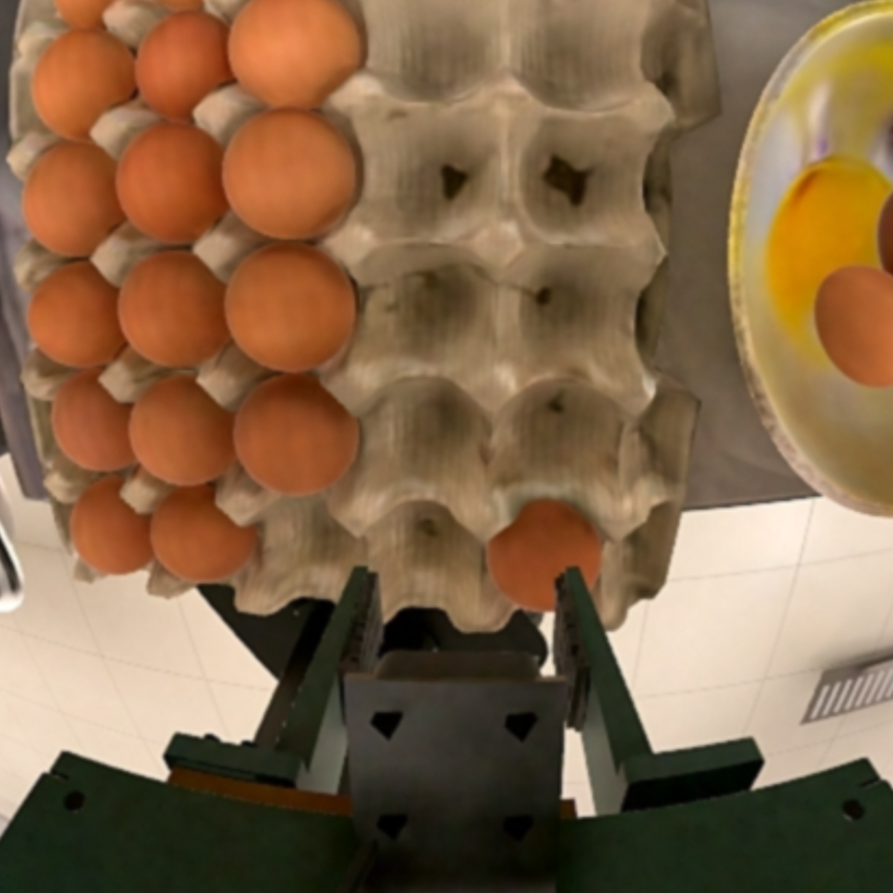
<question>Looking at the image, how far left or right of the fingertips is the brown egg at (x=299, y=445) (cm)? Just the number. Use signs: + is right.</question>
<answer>-5.6</answer>
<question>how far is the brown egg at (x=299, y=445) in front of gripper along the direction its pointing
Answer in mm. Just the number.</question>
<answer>33</answer>
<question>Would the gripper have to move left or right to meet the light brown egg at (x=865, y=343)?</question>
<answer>right</answer>
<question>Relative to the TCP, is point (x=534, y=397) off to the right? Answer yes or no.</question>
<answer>yes</answer>
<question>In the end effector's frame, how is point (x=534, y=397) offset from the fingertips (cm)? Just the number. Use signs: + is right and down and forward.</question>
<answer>(2.7, -4.0, 8.0)</answer>
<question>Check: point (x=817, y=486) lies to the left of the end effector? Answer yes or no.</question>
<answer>no</answer>
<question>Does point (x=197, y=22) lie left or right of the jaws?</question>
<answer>left</answer>
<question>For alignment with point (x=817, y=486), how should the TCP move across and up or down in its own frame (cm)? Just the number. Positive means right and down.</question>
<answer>(11.7, -2.9)</answer>
